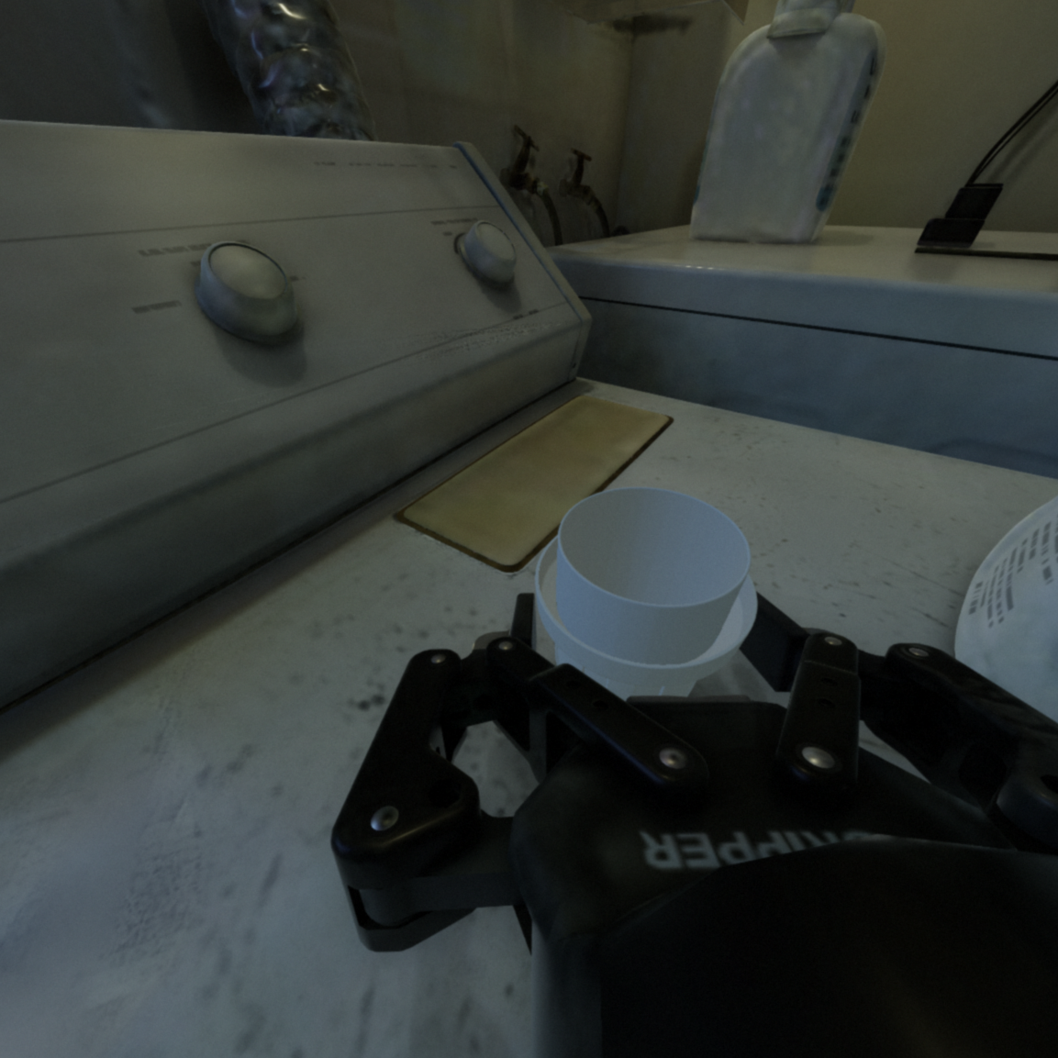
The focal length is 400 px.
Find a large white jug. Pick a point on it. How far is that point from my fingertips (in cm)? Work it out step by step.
Where the fingertips would meet: at (631, 603), depth ≈ 17.0 cm
Large white jug: at (751, 188), depth ≈ 51.2 cm
Forward = object depth - fingertip depth = 51.2 - 17.0 = 34.2 cm
Right of the fingertips ≈ 23.5 cm
Down from the fingertips ≈ -51.9 cm
Total distance = √(forward² + right² + down²) = √(34.2² + 23.5² + (-51.9)²) = 66.4 cm
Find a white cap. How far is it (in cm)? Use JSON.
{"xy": [641, 593], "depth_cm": 17.7}
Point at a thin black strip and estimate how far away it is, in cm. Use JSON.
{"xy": [1054, 258], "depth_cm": 40.9}
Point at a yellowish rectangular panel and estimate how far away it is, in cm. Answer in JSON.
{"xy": [509, 493], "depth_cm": 25.3}
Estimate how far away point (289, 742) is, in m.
0.14
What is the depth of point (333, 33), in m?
0.33
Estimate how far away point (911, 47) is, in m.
0.67
